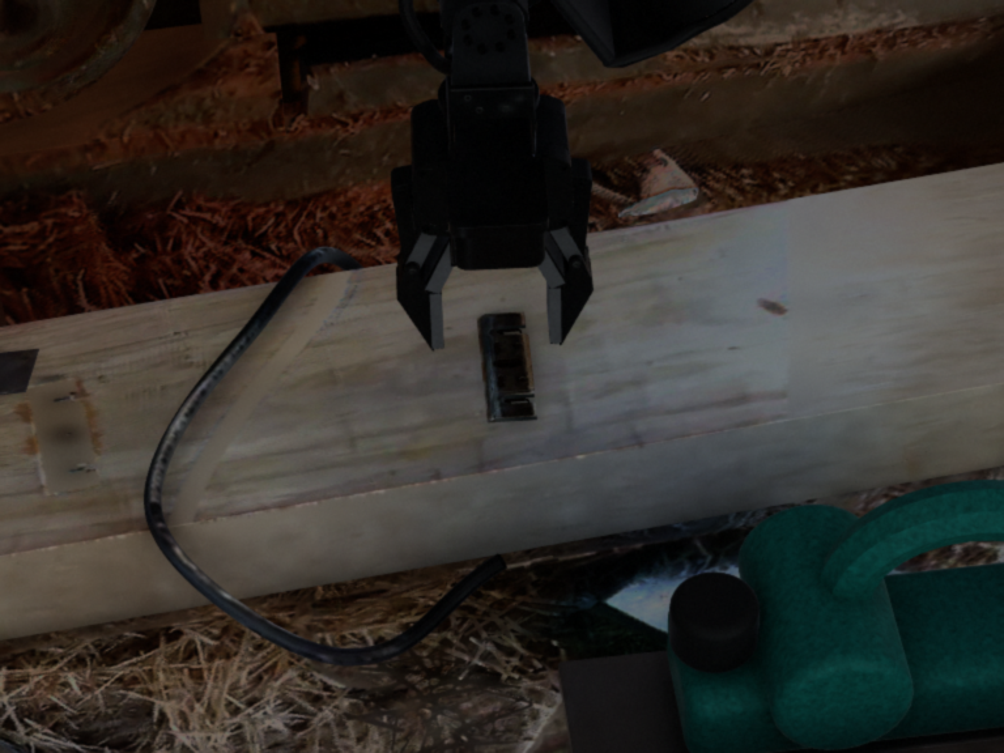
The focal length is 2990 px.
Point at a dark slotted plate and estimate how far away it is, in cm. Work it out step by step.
Pixel: (514, 383)
Endpoints: (482, 369), (531, 364)
Span in the image = sqrt((531 - 482)**2 + (369 - 364)**2) = 49 px
Real span ~ 2.7 cm
Depth = focal length * real span / span in the image = 2990 * 2.7 / 49 = 164.8 cm
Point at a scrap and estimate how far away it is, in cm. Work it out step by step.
Pixel: (686, 195)
Endpoints: (619, 216), (698, 189)
Span in the image = sqrt((698 - 619)**2 + (216 - 189)**2) = 83 px
Real span ~ 8.3 cm
Depth = focal length * real span / span in the image = 2990 * 8.3 / 83 = 299.0 cm
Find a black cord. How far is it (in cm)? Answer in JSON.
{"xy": [204, 387], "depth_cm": 158.0}
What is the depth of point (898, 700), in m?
1.44
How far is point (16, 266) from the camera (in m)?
2.72
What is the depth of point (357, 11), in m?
2.88
